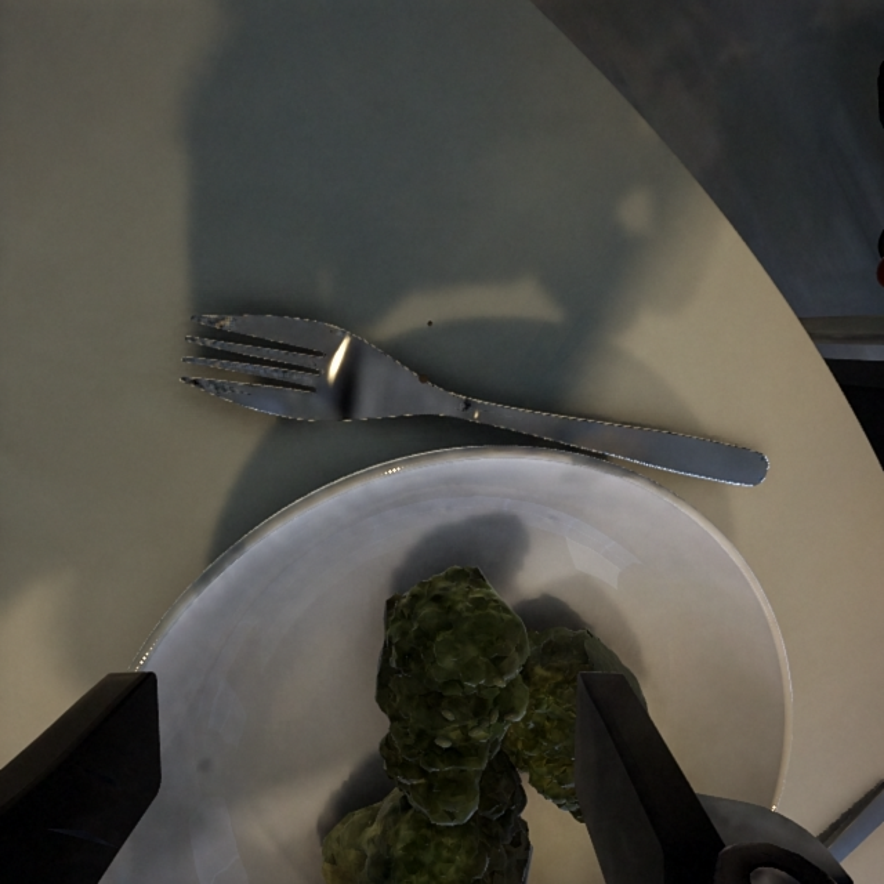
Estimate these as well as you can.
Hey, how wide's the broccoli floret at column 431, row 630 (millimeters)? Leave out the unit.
42
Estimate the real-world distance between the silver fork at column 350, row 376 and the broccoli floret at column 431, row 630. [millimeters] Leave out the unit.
75
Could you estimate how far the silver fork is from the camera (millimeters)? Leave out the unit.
174
